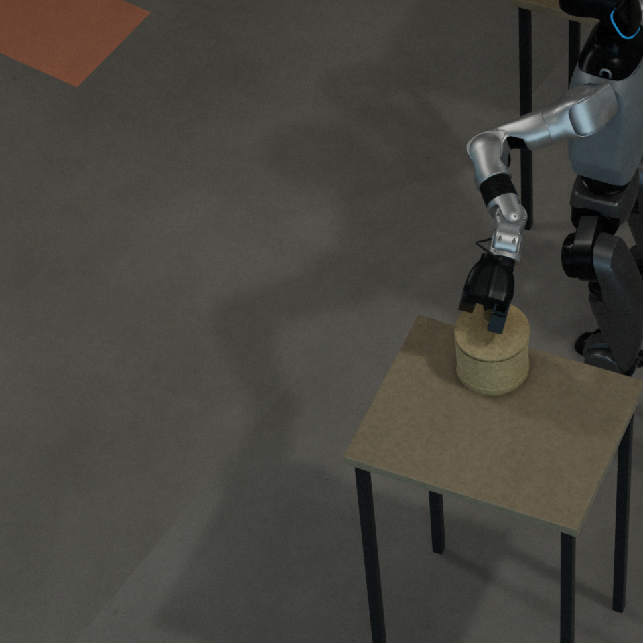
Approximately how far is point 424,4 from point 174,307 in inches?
43.82

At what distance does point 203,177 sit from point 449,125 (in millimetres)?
595

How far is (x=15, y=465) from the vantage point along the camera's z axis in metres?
5.325

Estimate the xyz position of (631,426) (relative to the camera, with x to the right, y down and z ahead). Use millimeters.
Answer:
(565, 192, 4521)

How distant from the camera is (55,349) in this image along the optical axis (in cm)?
552.5

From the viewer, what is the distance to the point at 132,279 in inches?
222.11

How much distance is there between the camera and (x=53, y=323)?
18.292 feet

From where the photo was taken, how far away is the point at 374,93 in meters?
5.966

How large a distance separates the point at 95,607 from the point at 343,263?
1.039 meters

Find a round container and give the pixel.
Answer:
(515,375)

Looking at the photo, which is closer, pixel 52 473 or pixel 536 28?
pixel 52 473

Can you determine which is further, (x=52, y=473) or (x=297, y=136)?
(x=297, y=136)

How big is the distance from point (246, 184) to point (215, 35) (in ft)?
1.686

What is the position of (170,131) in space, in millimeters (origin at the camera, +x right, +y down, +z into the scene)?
(-361, -454, 5934)

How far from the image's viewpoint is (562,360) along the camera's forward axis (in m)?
4.486

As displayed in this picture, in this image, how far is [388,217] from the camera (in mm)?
5707

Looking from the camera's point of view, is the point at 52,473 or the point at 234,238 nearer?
the point at 52,473

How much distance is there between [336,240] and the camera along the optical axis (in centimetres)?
567.3
